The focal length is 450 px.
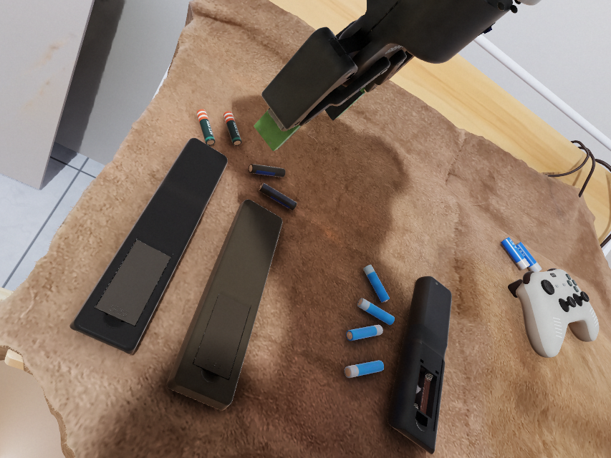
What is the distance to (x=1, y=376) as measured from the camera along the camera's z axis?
310mm

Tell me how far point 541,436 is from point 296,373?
1.110 feet

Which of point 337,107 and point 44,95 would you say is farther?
point 44,95

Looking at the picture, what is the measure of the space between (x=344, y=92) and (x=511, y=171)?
58.9 cm

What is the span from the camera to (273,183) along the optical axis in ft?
1.67

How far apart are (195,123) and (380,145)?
30.6 cm

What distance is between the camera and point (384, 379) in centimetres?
44.3

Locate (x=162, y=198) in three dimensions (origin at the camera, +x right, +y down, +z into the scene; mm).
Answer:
(-122, -26, 386)

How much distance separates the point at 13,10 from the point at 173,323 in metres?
0.81

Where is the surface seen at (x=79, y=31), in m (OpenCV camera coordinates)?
(-0.429, -0.374, 0.857)

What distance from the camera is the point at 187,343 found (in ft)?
1.10

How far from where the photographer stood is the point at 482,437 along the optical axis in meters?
0.47

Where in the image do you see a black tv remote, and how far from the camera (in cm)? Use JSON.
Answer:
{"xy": [183, 187], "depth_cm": 41.0}

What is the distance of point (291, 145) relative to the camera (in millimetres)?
566

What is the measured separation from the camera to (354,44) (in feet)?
0.83

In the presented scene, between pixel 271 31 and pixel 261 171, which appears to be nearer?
pixel 261 171

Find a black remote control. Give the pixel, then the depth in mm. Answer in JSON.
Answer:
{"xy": [425, 332], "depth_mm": 481}

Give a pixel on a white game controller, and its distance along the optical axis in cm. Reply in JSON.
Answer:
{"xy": [551, 315], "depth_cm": 55.0}

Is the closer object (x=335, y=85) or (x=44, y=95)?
(x=335, y=85)

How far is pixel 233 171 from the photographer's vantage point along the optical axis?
48.3 cm

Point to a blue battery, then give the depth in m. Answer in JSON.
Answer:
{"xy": [359, 333], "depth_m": 0.443}
